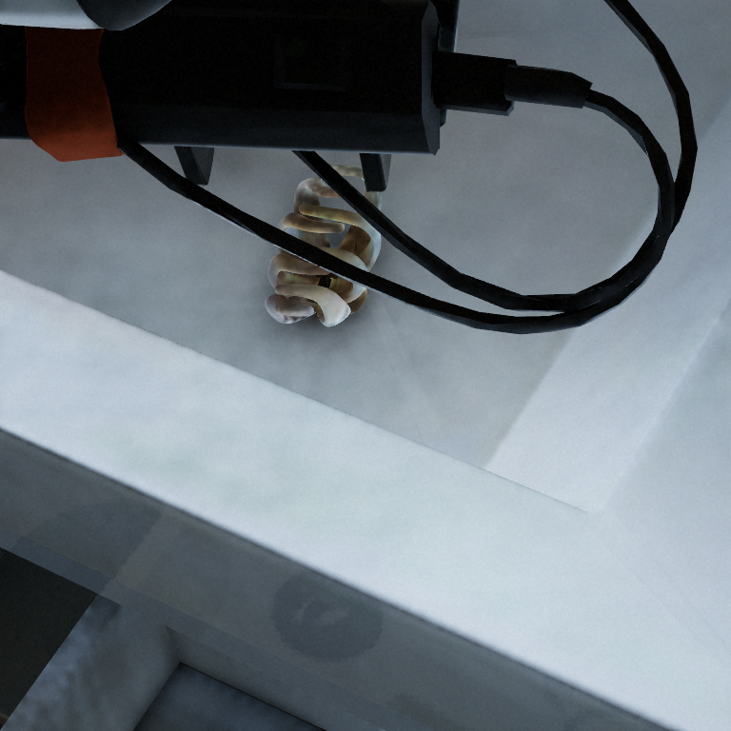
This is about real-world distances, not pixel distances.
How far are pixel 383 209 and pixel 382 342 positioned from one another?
0.218ft

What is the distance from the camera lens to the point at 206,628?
30.63 inches

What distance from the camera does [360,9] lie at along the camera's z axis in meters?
0.608

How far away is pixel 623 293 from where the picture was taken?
0.615 metres

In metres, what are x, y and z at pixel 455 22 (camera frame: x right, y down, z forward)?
(0.028, -0.106, 0.701)

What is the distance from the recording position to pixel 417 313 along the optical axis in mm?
838

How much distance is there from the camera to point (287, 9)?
24.02 inches

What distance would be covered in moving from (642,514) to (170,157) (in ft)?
1.130

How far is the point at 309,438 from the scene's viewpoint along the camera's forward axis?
655 millimetres

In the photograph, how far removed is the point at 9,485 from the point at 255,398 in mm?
92

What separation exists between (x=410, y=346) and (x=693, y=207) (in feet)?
0.377

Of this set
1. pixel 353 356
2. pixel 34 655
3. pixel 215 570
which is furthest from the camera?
pixel 34 655

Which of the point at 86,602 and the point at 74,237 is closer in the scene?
the point at 74,237

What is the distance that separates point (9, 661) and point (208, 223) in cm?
22.7

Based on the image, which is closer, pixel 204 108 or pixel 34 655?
pixel 204 108

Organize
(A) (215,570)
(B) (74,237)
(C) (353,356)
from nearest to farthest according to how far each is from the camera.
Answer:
(A) (215,570)
(C) (353,356)
(B) (74,237)

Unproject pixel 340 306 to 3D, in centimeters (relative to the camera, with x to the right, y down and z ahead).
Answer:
(-0.9, -2.1, 80.7)

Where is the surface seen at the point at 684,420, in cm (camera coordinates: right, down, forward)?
(9.1, 1.6, 64.2)

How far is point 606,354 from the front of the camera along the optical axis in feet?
2.464

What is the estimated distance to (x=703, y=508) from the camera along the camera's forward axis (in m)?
0.623

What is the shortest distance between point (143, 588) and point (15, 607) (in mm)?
299

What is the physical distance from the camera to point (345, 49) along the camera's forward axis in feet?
1.964

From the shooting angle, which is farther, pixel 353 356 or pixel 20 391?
pixel 353 356
